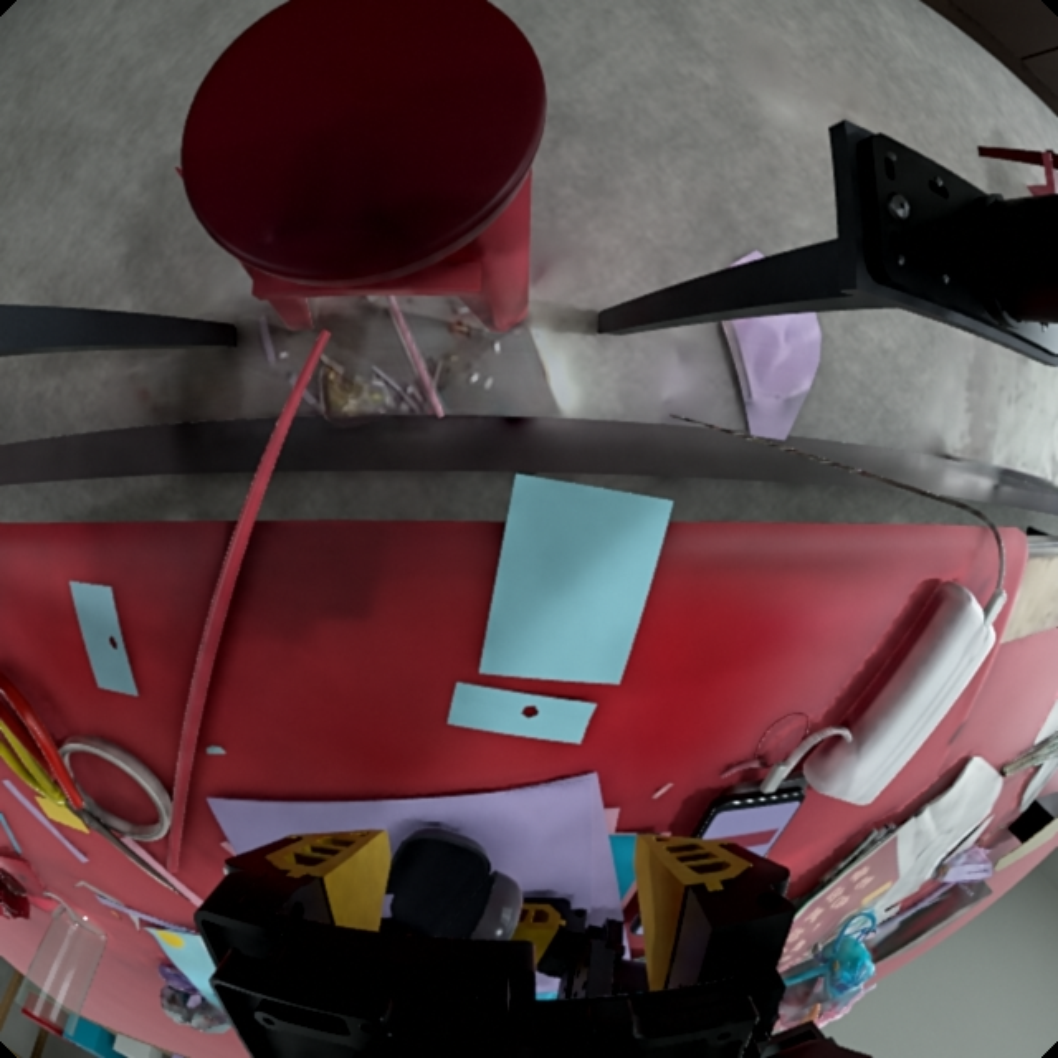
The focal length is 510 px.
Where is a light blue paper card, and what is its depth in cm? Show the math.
Position in the image: (541, 589)
Endpoints: (497, 572), (646, 599)
Apparent size = sqrt((646 - 497)^2 + (599 - 572)^2) = 151 px
Real size ≈ 6.3 cm
Depth = focal length * real size / apparent size = 510 * 6.3 / 151 = 21.3 cm
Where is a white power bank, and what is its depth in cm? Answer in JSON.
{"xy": [908, 671], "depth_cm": 22.5}
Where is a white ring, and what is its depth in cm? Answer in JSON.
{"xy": [141, 777], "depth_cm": 19.9}
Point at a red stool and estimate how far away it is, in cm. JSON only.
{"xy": [341, 136], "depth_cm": 31.9}
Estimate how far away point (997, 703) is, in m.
0.305
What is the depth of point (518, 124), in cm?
33.2
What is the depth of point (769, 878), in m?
0.089
